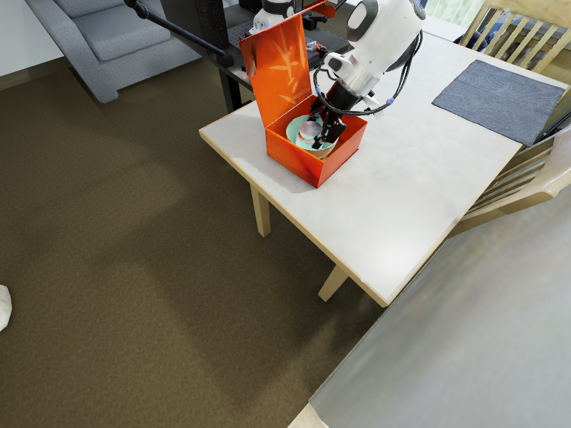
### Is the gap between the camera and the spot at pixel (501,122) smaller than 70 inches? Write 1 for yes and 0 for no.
1

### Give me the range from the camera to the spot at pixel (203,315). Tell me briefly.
Looks like 46.2 inches.

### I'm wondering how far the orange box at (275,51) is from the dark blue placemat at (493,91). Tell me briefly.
Just about 34.5 inches.

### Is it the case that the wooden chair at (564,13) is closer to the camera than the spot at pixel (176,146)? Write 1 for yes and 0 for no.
1

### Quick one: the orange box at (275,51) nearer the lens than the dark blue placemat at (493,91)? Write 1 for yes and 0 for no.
1

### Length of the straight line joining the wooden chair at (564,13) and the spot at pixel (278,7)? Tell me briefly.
Just about 50.7 inches.

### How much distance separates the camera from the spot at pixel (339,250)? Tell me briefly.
22.3 inches, roughly.

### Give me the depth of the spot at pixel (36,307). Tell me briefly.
I'd estimate 46.0 inches.

